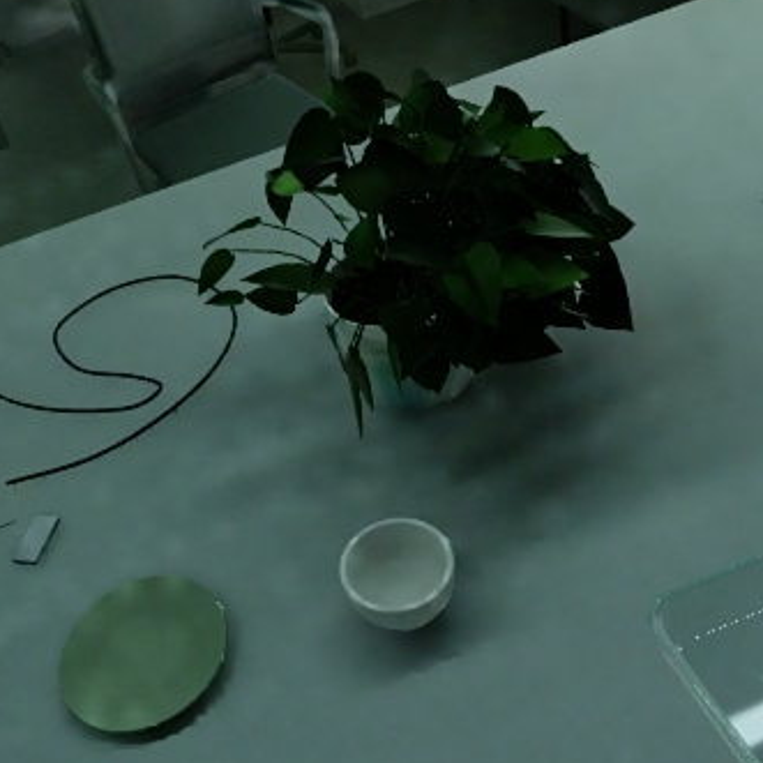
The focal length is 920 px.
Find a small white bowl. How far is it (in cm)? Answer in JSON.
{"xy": [409, 554], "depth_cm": 82.1}
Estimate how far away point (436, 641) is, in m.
0.78
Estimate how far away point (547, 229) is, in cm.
74.1
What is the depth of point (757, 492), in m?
0.81
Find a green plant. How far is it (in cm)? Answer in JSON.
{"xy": [476, 291], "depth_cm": 73.8}
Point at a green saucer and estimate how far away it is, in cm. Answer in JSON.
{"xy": [176, 618], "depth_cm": 85.8}
